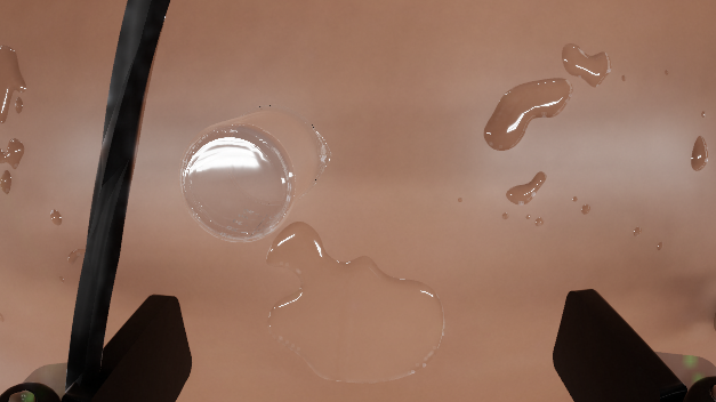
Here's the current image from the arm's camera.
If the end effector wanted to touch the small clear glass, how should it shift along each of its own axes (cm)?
left: 4.8; up: 1.8; forward: 4.2
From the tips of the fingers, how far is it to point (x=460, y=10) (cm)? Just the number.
13.9
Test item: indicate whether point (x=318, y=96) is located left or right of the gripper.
left
